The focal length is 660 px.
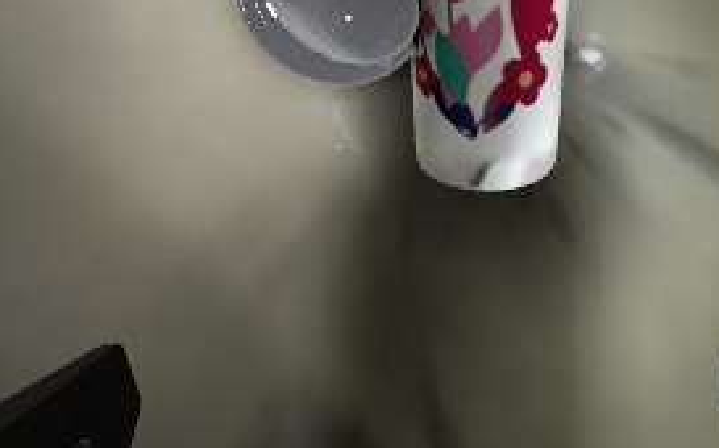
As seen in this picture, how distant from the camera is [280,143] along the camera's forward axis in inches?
13.77

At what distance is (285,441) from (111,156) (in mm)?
154

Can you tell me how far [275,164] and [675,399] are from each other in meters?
0.233

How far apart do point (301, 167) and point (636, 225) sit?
0.591 ft

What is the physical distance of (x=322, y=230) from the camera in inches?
14.06

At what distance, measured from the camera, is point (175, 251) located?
1.087ft

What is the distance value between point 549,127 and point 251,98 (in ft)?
0.490

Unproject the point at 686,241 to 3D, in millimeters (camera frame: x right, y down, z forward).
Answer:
(169, 9, 320)

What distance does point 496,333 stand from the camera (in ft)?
1.148

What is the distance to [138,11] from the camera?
307 millimetres

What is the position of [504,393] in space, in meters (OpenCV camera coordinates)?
(0.076, 0.088, 0.339)

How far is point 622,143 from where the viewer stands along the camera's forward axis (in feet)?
1.098

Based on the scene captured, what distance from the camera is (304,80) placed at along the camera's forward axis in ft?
1.136

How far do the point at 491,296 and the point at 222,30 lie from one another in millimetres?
193

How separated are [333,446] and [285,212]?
0.119 metres

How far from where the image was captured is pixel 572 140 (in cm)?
34.5

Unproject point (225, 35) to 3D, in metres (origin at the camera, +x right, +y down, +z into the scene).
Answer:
(-0.063, -0.091, 0.328)

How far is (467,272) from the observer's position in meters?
0.359
